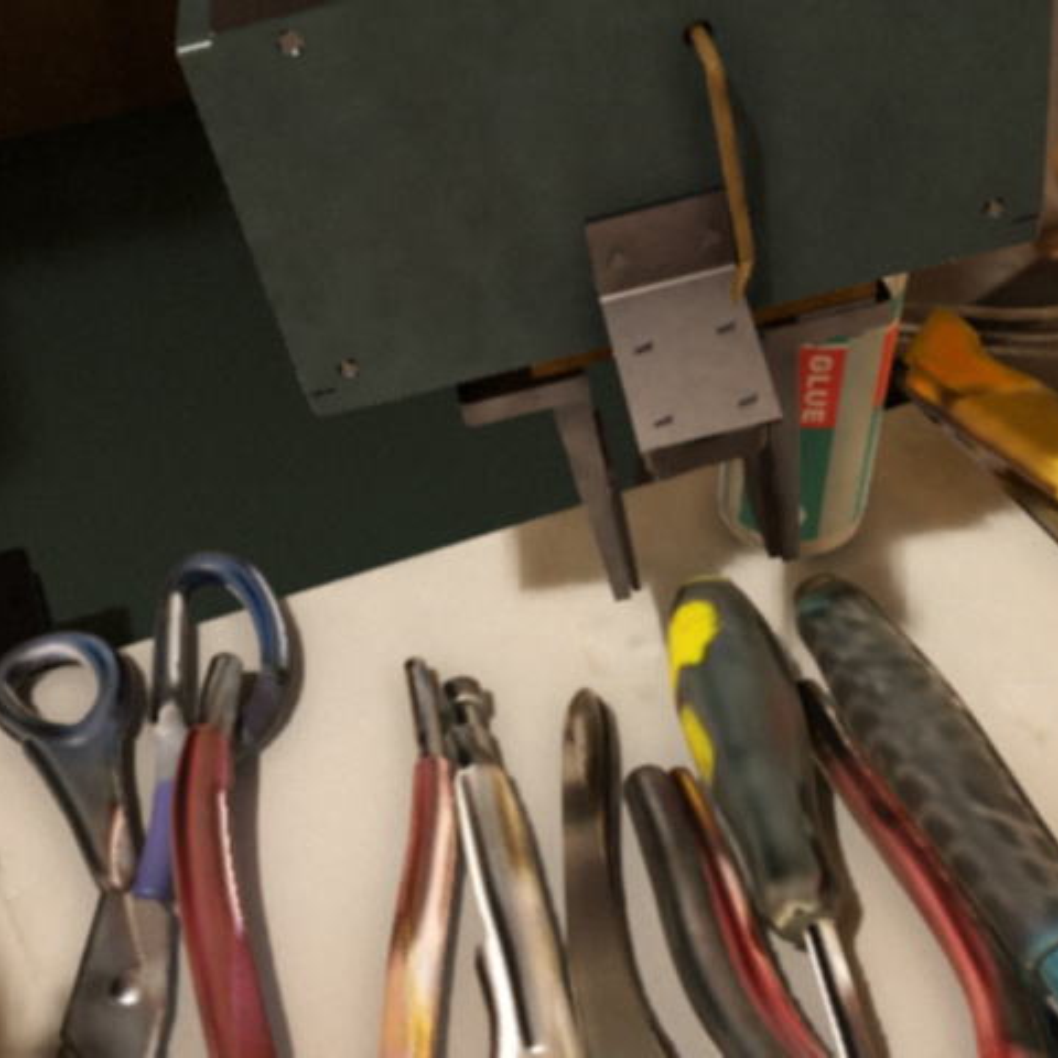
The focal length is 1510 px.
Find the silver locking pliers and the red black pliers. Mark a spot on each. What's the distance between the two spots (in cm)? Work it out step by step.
Silver locking pliers: at (481, 796), depth ≈ 36.8 cm
Red black pliers: at (688, 865), depth ≈ 34.8 cm
Offset in the image plane ≈ 4.9 cm
Depth offset = 36.8 - 34.8 = 2.0 cm
Distance = √(offset in the image plane² + depth offset²) = √(4.9² + 2.0²) = 5.3 cm
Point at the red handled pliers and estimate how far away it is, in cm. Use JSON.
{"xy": [197, 862], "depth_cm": 35.3}
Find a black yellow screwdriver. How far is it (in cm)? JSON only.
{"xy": [741, 757], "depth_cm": 35.5}
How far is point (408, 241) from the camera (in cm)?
28.3
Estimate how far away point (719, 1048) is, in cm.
32.1
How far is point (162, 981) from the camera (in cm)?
34.3
